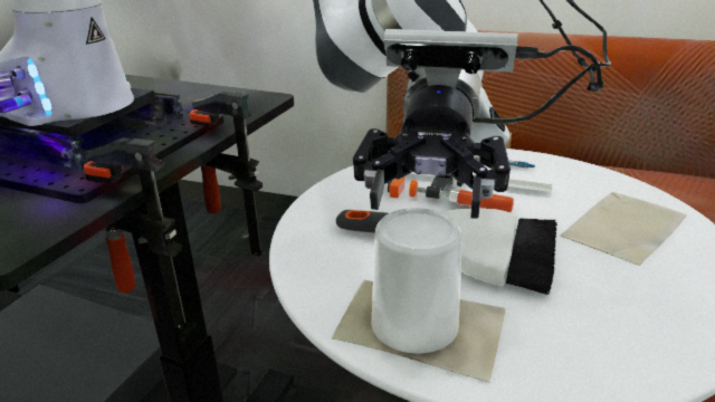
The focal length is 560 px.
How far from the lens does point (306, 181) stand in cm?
221.2

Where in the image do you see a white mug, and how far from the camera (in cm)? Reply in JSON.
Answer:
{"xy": [412, 303], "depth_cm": 52.8}

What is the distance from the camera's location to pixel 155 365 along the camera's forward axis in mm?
1322

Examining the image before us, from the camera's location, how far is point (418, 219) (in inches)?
21.93

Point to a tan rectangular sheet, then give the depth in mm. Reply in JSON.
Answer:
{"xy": [470, 355], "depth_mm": 552}

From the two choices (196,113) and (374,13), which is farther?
(196,113)

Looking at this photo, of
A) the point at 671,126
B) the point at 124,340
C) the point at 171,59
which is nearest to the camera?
the point at 124,340

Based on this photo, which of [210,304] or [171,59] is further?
[171,59]

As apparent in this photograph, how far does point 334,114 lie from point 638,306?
5.057 ft

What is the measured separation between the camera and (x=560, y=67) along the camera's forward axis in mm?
1546

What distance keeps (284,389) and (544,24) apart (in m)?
1.283

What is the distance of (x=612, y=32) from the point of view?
5.378 ft

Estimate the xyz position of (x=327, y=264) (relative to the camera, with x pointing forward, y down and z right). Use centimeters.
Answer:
(69.9, 7.9, -3.7)

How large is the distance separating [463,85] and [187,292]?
59.0 centimetres

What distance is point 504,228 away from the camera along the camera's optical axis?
717 mm

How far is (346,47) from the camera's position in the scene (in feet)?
2.204

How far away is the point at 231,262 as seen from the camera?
2.008 m

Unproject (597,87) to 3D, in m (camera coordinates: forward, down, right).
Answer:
(0.572, -0.116, 0.246)

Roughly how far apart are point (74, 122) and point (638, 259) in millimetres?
757
